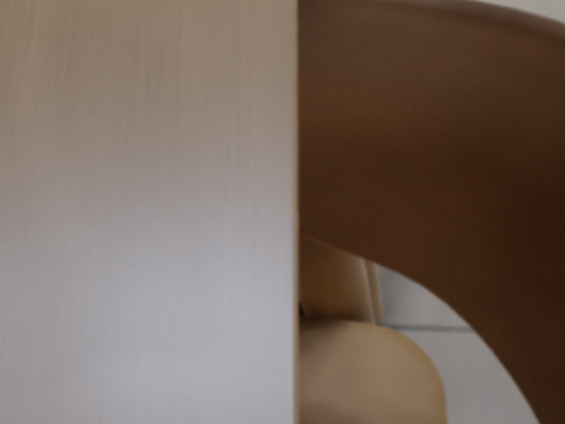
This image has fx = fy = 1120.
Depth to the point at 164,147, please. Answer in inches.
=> Approximately 12 in.
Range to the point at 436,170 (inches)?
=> Depth: 17 in.
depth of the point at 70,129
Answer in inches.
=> Looks like 12 in.
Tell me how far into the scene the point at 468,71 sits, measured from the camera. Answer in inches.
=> 15 in.
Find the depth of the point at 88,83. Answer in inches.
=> Maybe 12 in.
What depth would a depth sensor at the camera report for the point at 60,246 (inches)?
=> Somewhere near 11 in.
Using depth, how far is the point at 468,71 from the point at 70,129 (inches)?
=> The distance is about 6 in.
